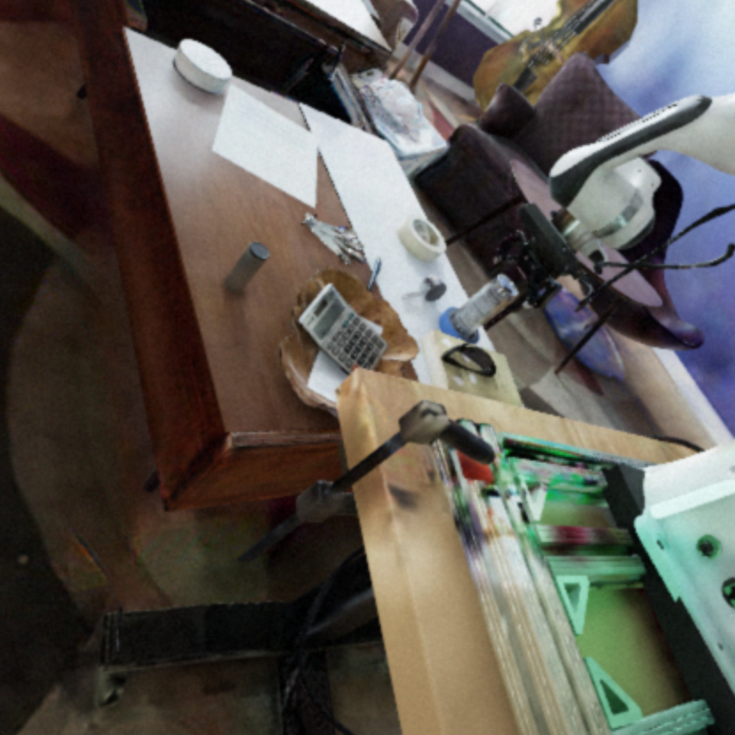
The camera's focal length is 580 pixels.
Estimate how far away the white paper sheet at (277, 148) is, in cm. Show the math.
Real size ≈ 21.5 cm
Edge pixels: (221, 116), (316, 171)
Size in pixels = √((316 − 221)² + (171 − 116)²) = 110 px
Distance = focal length × real size / size in pixels = 580 × 21.5 / 110 = 113.4 cm
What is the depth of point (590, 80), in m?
2.584
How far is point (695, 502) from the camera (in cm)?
46.7
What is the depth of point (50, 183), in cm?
129.4
